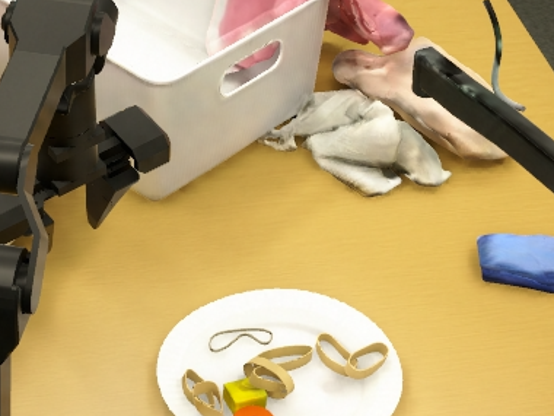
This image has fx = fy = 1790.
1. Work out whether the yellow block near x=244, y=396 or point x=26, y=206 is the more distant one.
Comparing point x=26, y=206 and the yellow block near x=244, y=396, the more distant object is the yellow block near x=244, y=396.
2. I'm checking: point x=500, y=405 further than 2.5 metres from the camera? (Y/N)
N.
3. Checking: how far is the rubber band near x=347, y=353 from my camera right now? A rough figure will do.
The distance between the lens and the rubber band near x=347, y=353 is 1.7 metres.
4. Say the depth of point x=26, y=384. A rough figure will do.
The camera sees point x=26, y=384 at a depth of 1.6 metres.
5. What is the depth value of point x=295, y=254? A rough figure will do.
The camera is separated from point x=295, y=254 by 1.8 metres.
